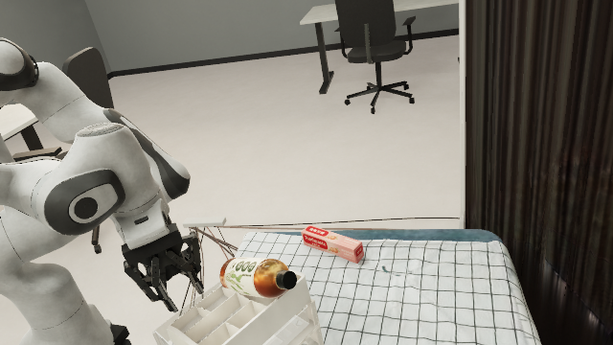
Distance from camera to the brown tea bottle at 236,276: does it exceed 61 cm? Reply YES or NO.
YES
please estimate depth for the surface at 173,182
Report lengths in cm.
104 cm
How far off is the pink toothpaste box at 336,244 from whoever took this picture (cm)?
119 cm
In this picture, how far from the camera is the surface at 532,14 (cm)?
104 cm
Is the distance from the camera to the surface at 600,340 smaller than the distance from the camera to the surface at 85,314? Reply YES or NO.
NO
farther from camera: the surface at 531,274 or the surface at 500,267?
the surface at 531,274
From the pink toothpaste box at 336,244, how far is the brown tea bottle at 236,276 (cm)?
43 cm
